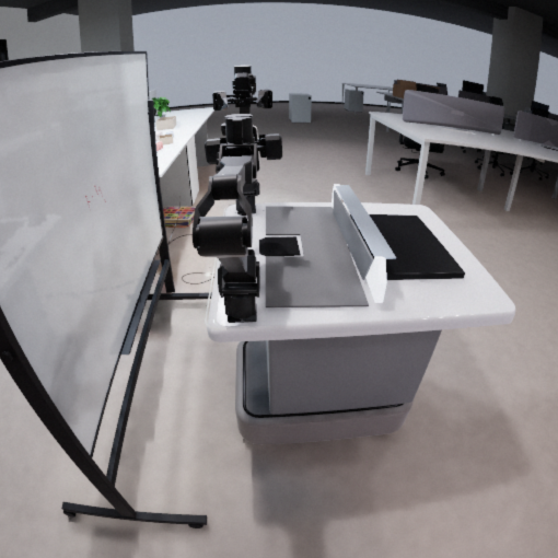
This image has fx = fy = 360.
The distance between the lens and the grey mat at column 315, row 277 is 0.9 m.
Comparing how far pixel column 94, row 520 and the whiteboard at column 59, row 239 are from the camera, the farther is pixel column 94, row 520.
Measured in 3D, the distance from pixel column 523, row 465 to the whiteboard at column 59, row 239 is 1.8 m.
The distance between the lens and pixel column 515, row 333 is 1.8 m.
